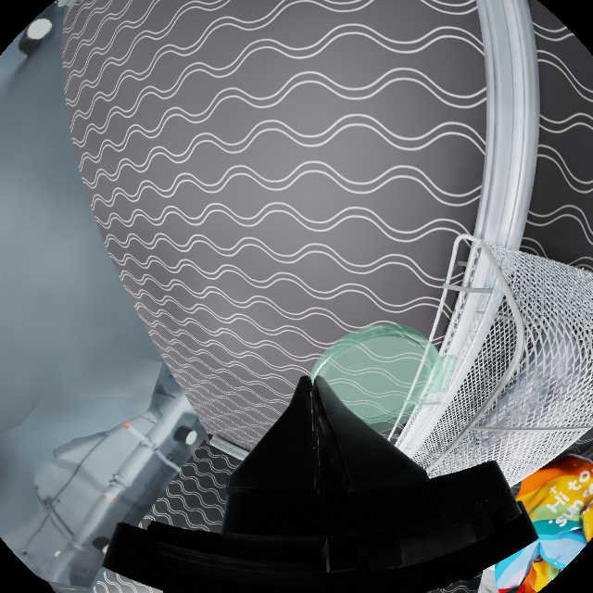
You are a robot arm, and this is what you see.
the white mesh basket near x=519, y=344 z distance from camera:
7.6 cm
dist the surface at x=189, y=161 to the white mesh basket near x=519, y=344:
32.3 cm
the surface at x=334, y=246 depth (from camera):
25.2 cm
